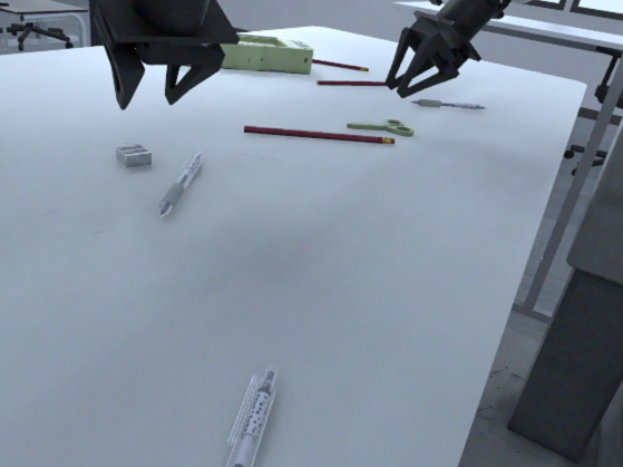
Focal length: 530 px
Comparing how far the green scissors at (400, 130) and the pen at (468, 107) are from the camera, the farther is the pen.
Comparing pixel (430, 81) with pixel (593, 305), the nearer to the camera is pixel (430, 81).
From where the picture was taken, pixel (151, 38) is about 39.5 centimeters away.
